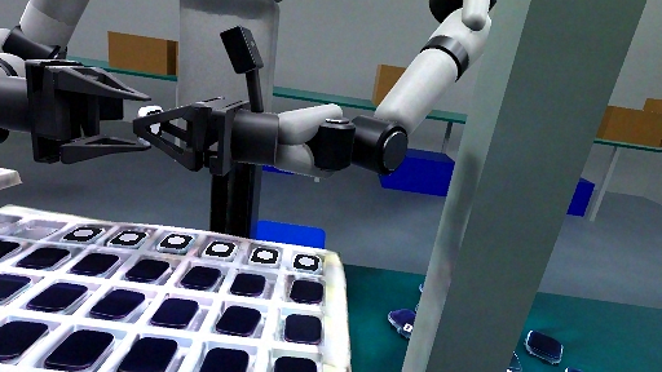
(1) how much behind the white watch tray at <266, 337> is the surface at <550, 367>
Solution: 0.091 meters
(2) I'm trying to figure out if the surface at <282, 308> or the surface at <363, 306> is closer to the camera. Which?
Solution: the surface at <282, 308>
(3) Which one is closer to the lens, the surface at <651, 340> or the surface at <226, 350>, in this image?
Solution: the surface at <226, 350>
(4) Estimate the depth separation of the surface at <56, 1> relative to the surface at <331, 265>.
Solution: 0.106 meters
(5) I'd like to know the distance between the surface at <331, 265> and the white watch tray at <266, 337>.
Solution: 0.157 meters
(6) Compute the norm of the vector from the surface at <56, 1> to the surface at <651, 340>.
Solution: 1.008 meters
